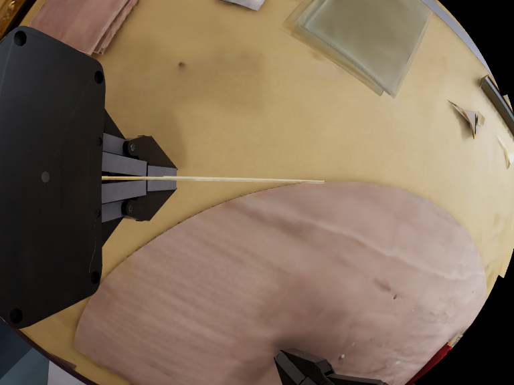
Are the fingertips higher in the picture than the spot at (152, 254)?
yes
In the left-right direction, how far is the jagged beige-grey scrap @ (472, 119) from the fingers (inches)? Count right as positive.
+13.5
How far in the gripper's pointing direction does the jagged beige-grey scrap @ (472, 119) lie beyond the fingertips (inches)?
5.2
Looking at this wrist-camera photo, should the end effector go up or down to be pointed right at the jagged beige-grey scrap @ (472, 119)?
up
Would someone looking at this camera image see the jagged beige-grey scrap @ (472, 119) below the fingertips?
no
